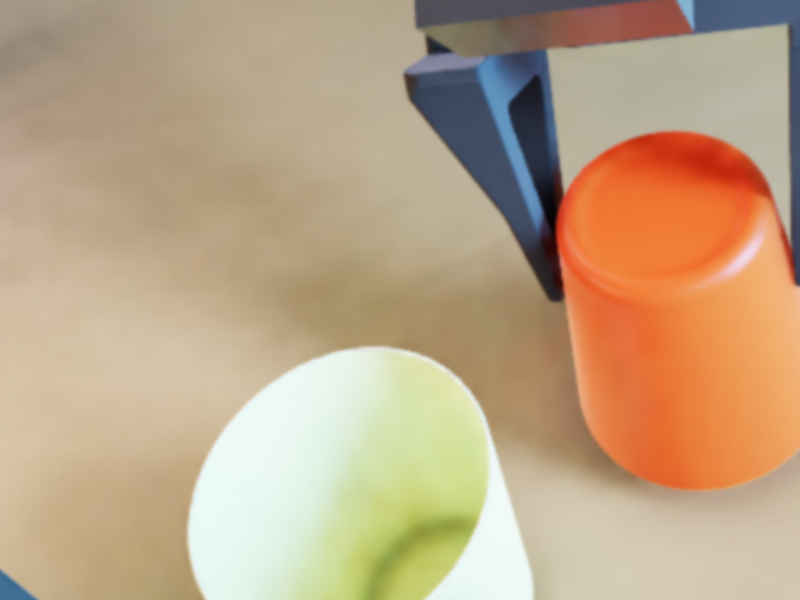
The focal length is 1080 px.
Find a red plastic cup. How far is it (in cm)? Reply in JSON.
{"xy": [701, 400], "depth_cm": 28.2}
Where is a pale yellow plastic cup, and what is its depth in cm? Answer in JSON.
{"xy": [316, 542], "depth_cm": 31.2}
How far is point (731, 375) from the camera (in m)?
0.277
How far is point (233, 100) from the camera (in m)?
0.495
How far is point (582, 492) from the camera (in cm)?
33.6
